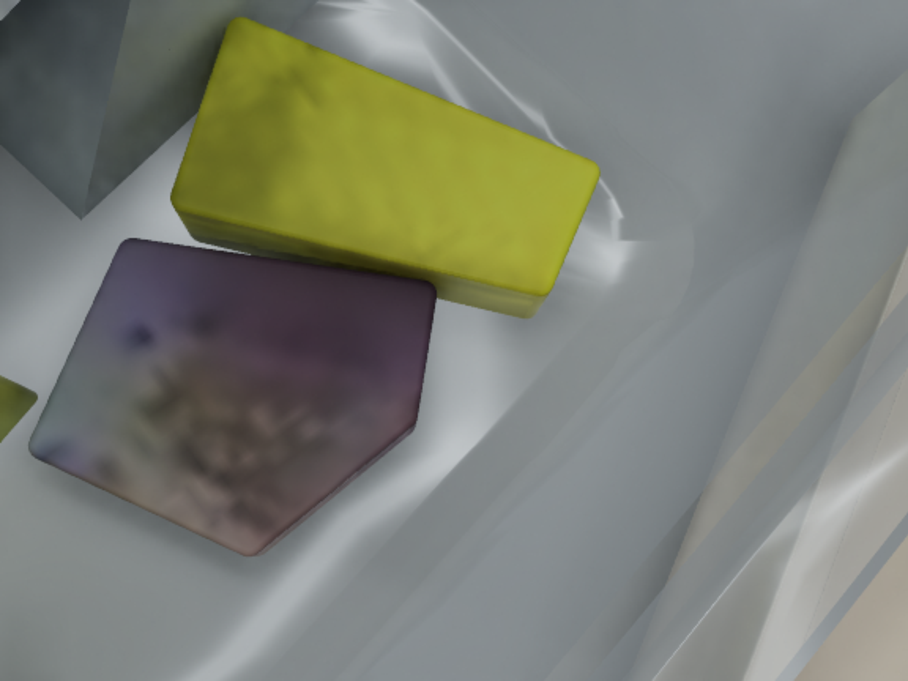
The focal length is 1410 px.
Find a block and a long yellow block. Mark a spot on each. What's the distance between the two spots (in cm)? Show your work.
Block: pixel (254, 410), depth ≈ 20.0 cm
Long yellow block: pixel (320, 130), depth ≈ 20.1 cm
Offset in the image plane ≈ 4.1 cm
Depth offset = 20.1 - 20.0 = 0.1 cm
Total distance = √(offset in the image plane² + depth offset²) = √(4.1² + 0.1²) = 4.1 cm
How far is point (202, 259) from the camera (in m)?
0.202
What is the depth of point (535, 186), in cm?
20.4
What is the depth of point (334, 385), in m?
0.202
